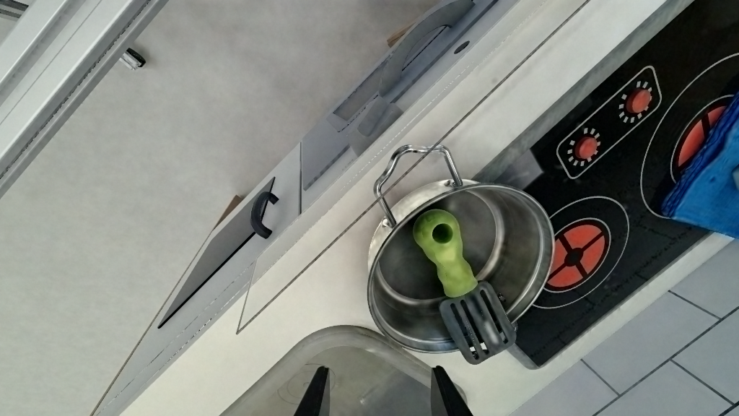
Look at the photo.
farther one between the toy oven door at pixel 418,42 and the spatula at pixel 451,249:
the toy oven door
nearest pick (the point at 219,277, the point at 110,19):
the point at 110,19
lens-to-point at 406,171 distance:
109 mm
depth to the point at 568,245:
189 mm
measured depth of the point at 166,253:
810 mm
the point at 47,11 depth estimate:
98 mm
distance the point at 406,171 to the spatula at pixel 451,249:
50 mm
